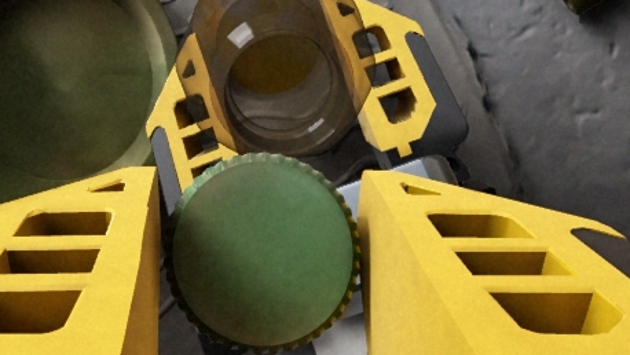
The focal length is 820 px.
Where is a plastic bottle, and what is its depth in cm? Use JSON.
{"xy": [266, 35], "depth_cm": 16.7}
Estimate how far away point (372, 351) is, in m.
0.115
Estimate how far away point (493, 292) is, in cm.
8.0
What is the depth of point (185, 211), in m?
0.117
